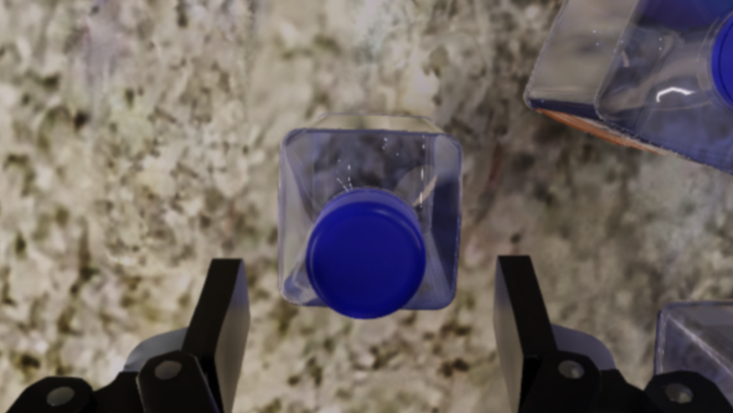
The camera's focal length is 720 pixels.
Say whether the water bottle at (635, 86) is located less than 9 centimetres from the camera that shot this. Format: JSON

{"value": false}

How far away from the viewer does the surface at (360, 32) sit in cm? Format: JSON

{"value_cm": 35.1}

How far does the surface at (189, 128) lie from the point of view of this shot in cm? Format: JSON

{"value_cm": 36.1}

